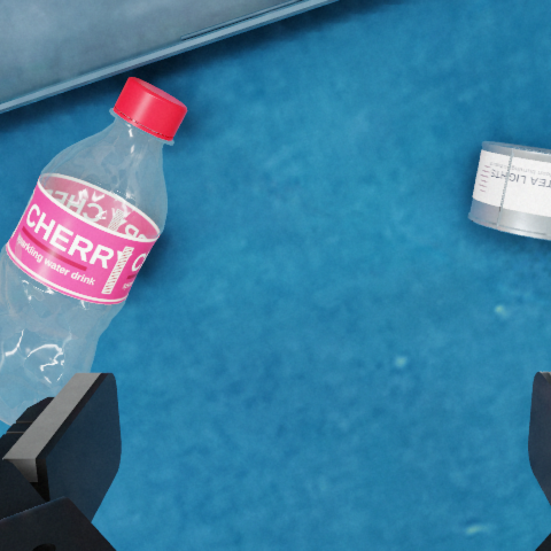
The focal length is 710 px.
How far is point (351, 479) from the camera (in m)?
0.406
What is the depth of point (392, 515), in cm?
41.2
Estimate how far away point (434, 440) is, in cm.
40.0
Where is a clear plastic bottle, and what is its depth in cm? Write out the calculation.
Position in the image: (70, 216)
Endpoints: (9, 239), (126, 300)
Span in the image = √((126 - 9)² + (300 - 239)²) = 132 px
Actual span ≈ 5.9 cm
Distance from the camera = focal length × actual span / span in the image = 710 × 5.9 / 132 = 31.7 cm
